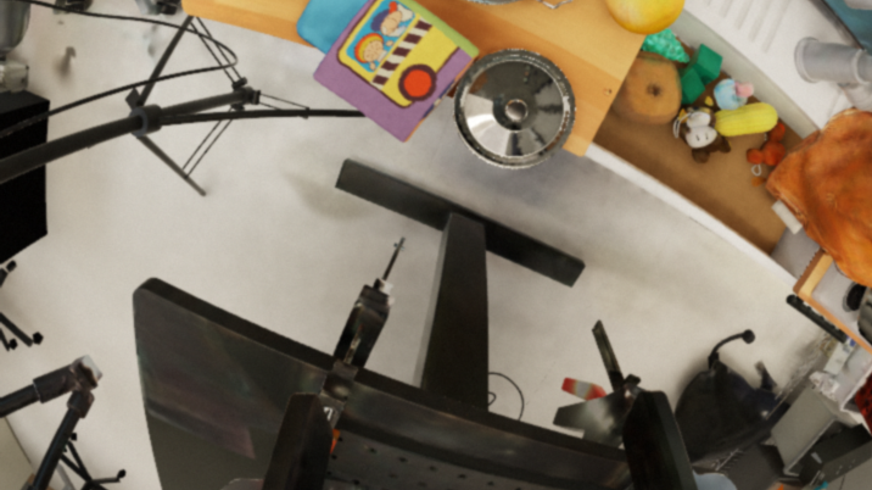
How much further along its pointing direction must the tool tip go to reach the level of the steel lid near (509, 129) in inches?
10

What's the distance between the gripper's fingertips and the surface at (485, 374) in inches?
16

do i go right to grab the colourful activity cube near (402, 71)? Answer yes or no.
no

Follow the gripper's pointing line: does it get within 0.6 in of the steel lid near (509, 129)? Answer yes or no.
no

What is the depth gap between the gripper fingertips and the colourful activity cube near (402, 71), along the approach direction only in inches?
7

